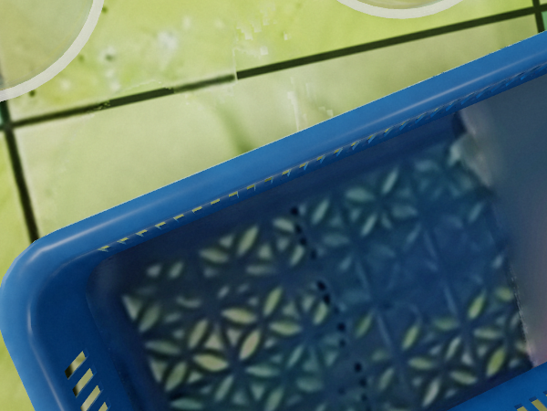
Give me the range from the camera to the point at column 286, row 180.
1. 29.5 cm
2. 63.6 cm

1

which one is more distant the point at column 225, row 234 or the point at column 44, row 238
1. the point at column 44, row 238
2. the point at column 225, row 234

2

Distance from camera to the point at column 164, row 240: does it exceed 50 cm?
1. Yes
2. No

2

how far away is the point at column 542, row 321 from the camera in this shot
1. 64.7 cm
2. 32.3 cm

2

